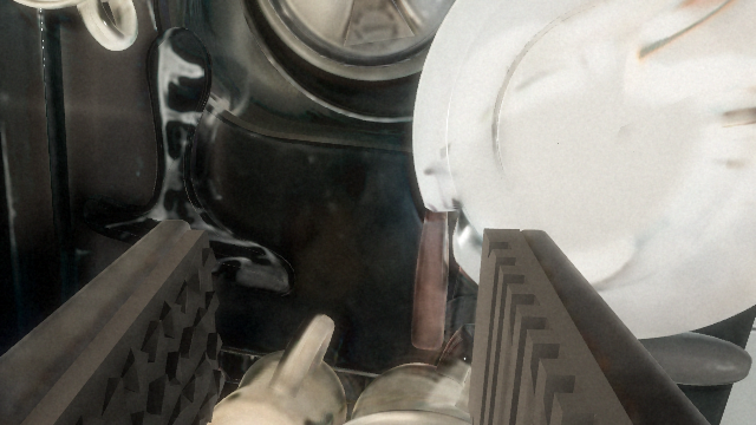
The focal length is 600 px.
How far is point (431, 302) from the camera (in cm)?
40.7
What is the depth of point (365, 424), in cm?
25.0
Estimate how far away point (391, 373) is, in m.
0.319
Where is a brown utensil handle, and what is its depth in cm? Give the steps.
Pixel: (430, 244)
Edge pixels: (416, 278), (447, 280)
Apparent span = √((447 − 416)² + (280 − 278)²) = 31 px
True span ≈ 2.1 cm
Distance = focal length × true span / apparent span = 600 × 2.1 / 31 = 40.6 cm
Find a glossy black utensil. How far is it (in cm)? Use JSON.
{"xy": [174, 116], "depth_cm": 37.7}
